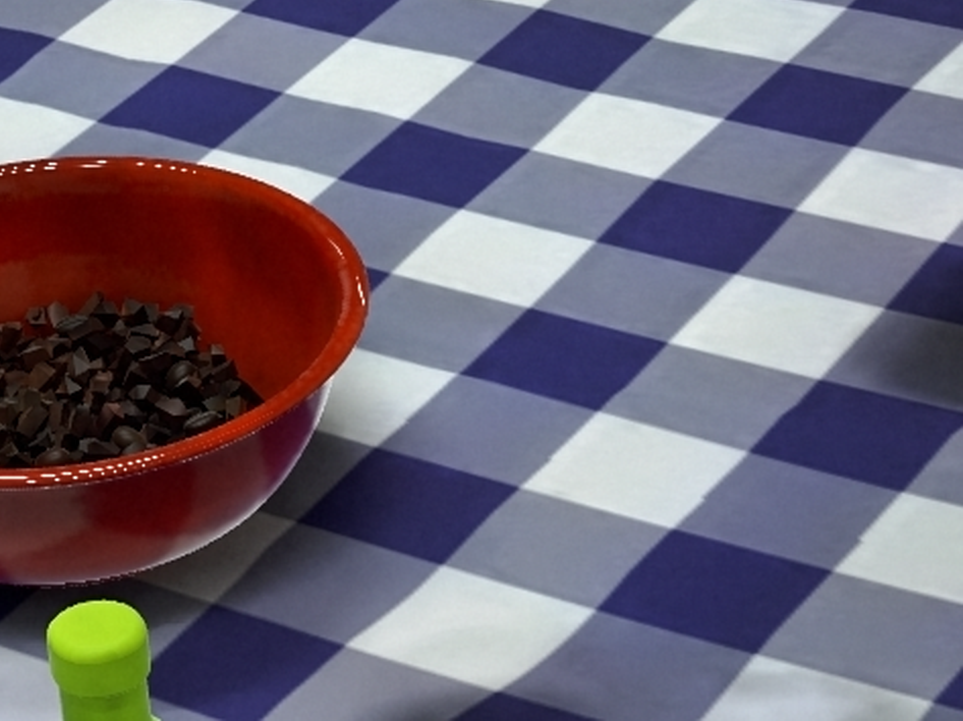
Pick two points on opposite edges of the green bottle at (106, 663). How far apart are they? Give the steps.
True size ≈ 2.0 cm
Edge pixels: (51, 671), (150, 657)
Size in pixels = sqrt((150 - 51)^2 + (671 - 657)^2) = 100 px
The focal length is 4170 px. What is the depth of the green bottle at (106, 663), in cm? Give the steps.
Depth = focal length * true size / size in pixels = 4170 * 2.0 / 100 = 83.4 cm
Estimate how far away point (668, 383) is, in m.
1.116
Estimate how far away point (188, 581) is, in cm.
105.9
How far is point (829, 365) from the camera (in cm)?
111.5
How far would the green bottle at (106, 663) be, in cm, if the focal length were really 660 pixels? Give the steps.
Depth = focal length * true size / size in pixels = 660 * 2.0 / 100 = 13.2 cm
